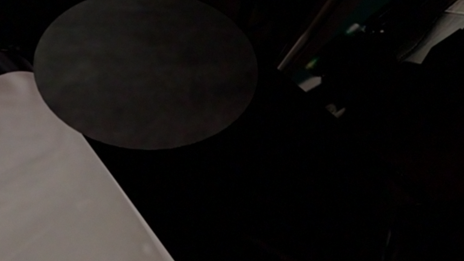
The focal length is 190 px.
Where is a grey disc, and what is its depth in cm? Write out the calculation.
Position in the image: (152, 51)
Endpoints: (33, 69), (258, 69)
Size in pixels = 258 - 33 = 225 px
Actual size ~ 7.3 cm
Depth = focal length * actual size / size in pixels = 190 * 7.3 / 225 = 6.2 cm
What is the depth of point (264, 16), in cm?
36.3
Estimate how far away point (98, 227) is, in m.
0.173
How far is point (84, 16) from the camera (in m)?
0.070
